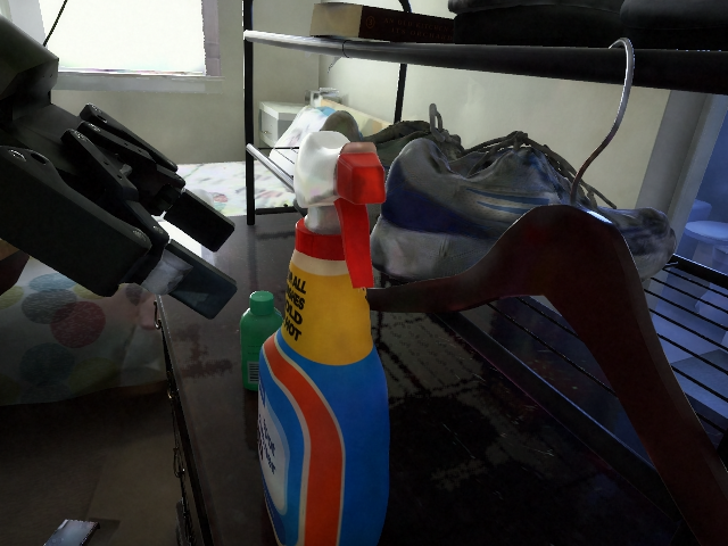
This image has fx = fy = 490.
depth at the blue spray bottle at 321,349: 0.268 m.
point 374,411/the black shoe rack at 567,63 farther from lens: Point 374,411.
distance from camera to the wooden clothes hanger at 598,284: 0.217 m.
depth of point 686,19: 0.195 m.
